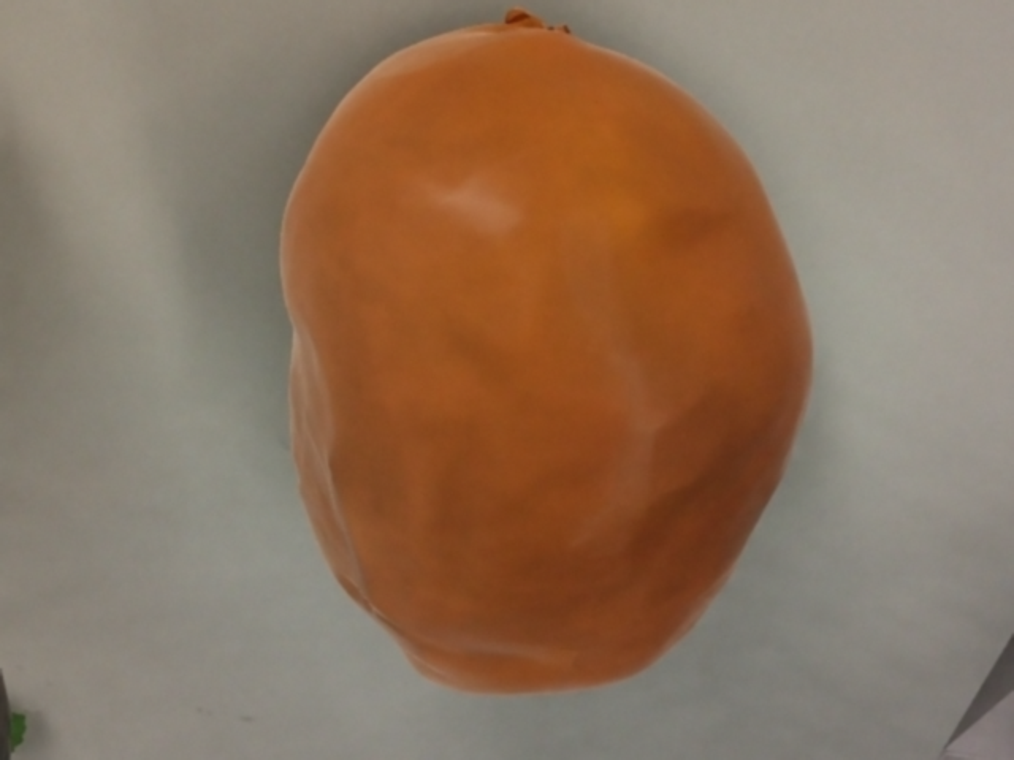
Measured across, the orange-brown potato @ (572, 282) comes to 0.058 m.
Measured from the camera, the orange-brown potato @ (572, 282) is 0.103 m away.
